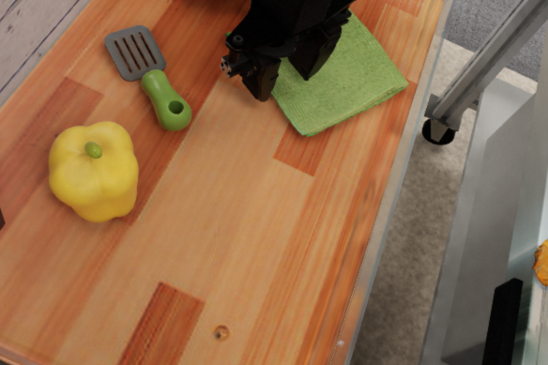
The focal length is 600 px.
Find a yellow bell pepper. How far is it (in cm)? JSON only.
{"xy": [101, 172], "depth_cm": 31.7}
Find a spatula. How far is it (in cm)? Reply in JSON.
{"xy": [179, 115], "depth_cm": 38.6}
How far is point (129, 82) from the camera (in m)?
0.410
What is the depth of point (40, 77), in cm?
39.6
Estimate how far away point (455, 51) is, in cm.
124.6
